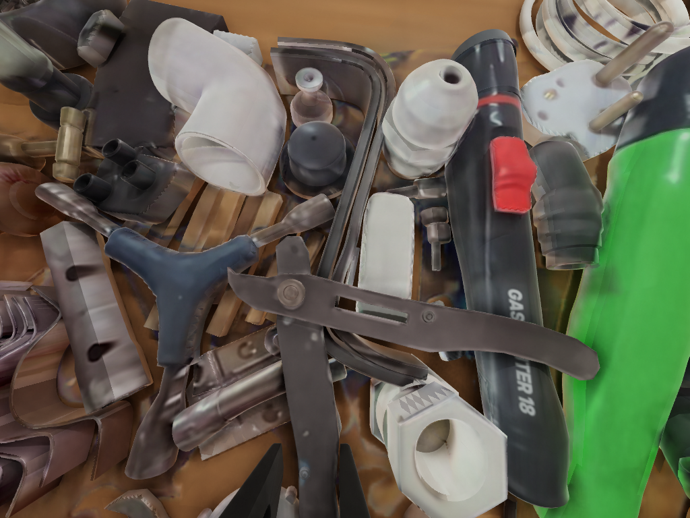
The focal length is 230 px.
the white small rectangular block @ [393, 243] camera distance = 92 mm
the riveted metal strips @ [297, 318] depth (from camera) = 79 mm
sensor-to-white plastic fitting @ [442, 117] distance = 78 mm
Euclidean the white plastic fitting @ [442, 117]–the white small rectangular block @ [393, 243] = 45 mm
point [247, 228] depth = 108 mm
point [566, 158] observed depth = 103 mm
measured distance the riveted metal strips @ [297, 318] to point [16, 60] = 150 mm
